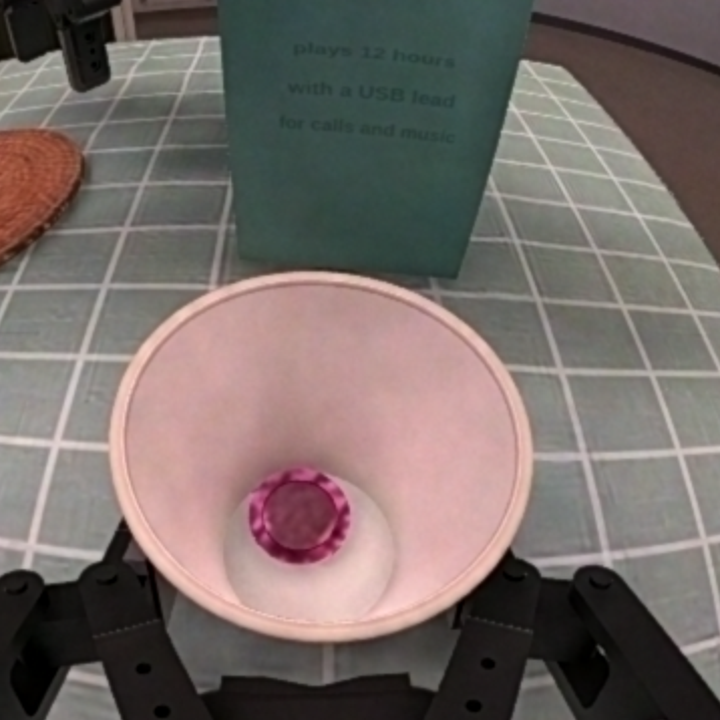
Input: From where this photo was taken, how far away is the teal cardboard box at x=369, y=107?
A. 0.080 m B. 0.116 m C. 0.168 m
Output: C. 0.168 m
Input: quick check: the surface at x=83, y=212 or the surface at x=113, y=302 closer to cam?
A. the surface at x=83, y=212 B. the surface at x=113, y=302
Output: B. the surface at x=113, y=302
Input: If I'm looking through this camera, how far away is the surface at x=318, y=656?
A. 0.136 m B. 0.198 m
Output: A. 0.136 m
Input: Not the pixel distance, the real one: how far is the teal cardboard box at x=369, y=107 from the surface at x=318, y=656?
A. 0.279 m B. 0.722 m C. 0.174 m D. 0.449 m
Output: C. 0.174 m
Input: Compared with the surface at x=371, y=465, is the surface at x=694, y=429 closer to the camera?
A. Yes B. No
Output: B. No
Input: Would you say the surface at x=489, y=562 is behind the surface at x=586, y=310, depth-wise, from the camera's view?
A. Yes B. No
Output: B. No
